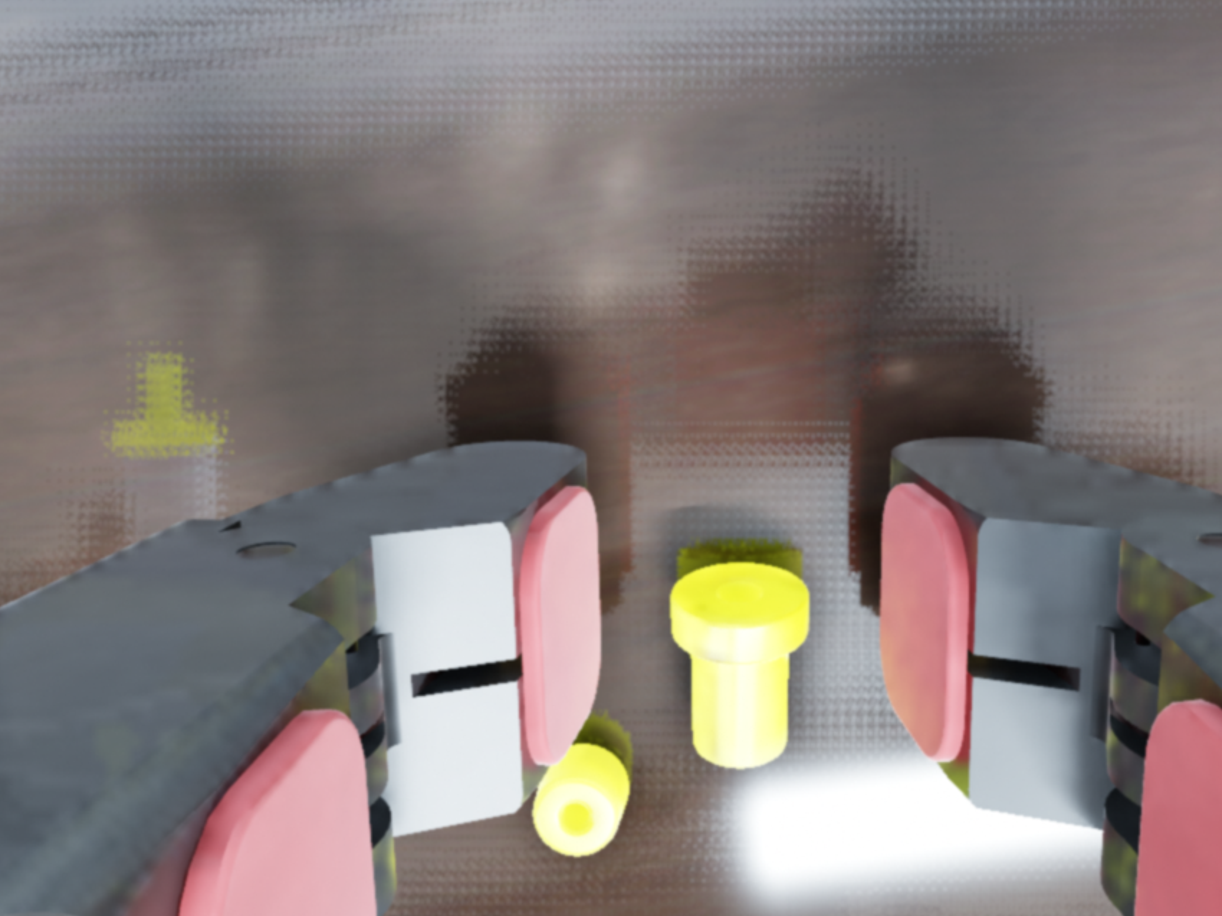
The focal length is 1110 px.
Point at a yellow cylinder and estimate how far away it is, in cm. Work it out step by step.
Pixel: (567, 790)
Endpoints: (562, 852), (599, 746)
Apparent size = sqrt((599 - 562)^2 + (852 - 746)^2) = 112 px
Actual size: about 1.8 cm
Depth = focal length * actual size / apparent size = 1110 * 1.8 / 112 = 17.8 cm
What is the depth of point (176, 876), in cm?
6.8
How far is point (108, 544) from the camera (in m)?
0.192
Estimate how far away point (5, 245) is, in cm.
18.3
